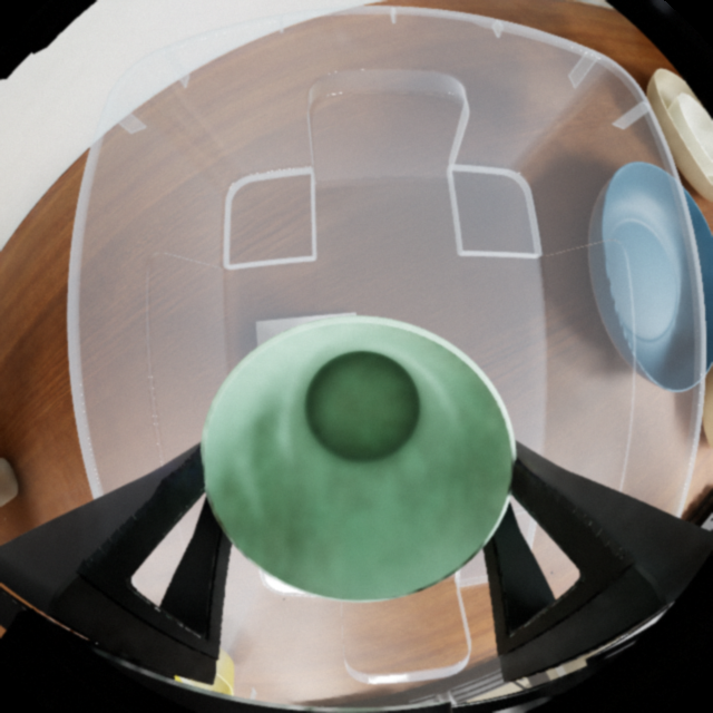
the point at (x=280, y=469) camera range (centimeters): 11.0
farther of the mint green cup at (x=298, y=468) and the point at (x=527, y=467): mint green cup at (x=298, y=468)
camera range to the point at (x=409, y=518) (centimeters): 10.1
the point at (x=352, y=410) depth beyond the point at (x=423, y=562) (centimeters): 7.2
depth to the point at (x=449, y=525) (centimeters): 8.5
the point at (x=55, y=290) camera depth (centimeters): 22.8
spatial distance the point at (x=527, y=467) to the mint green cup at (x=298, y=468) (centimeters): 8.7
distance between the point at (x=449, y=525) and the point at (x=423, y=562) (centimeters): 1.4
